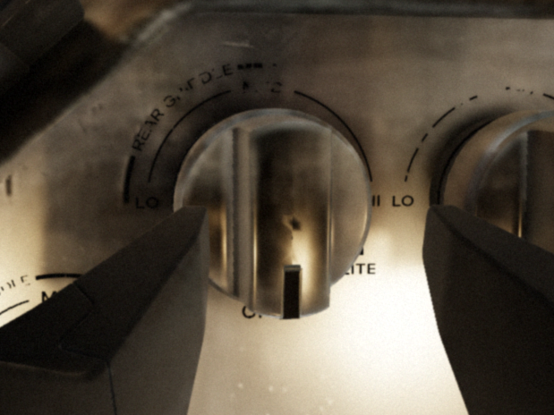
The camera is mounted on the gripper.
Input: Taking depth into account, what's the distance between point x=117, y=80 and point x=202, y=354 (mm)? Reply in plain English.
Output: Point x=202, y=354 lies at a distance from point x=117, y=80 of about 69 millimeters.
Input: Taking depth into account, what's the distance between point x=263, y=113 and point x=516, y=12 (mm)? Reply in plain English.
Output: Point x=516, y=12 lies at a distance from point x=263, y=113 of about 72 millimeters.
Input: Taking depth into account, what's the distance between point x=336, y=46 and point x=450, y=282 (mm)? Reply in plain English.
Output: Point x=450, y=282 lies at a distance from point x=336, y=46 of about 77 millimeters.
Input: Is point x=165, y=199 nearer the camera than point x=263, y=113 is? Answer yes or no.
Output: No
